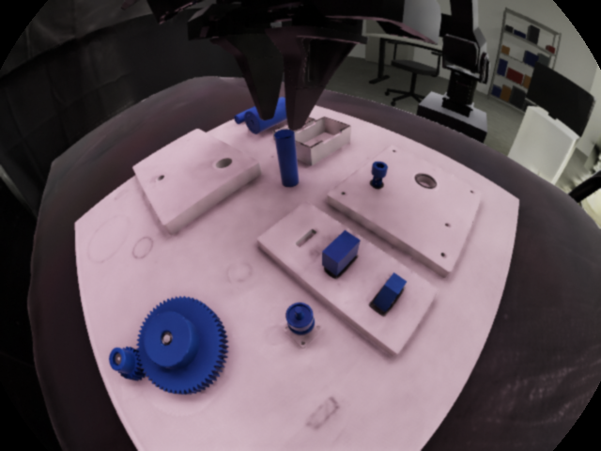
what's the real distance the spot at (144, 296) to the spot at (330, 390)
5.6 inches or so.
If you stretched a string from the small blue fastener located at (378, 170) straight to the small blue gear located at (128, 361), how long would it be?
Looks like 8.5 inches.
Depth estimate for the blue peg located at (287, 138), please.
Depth: 6.6 inches.
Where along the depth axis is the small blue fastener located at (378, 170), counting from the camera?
Its depth is about 6.7 inches.
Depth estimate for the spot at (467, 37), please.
I'd say 8.5 inches.
